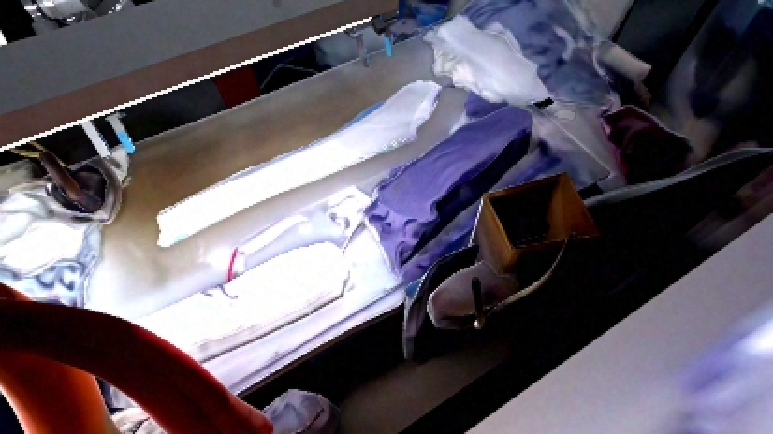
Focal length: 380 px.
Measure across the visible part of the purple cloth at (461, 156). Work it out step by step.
Physical size ~ 48.6 cm
Opposite edges: (376, 239), (515, 106)
Apparent size = sqrt((515 - 376)**2 + (239 - 106)**2) = 192 px
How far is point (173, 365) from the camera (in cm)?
37.7
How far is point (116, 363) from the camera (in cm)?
32.2
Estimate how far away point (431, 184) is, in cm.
89.3
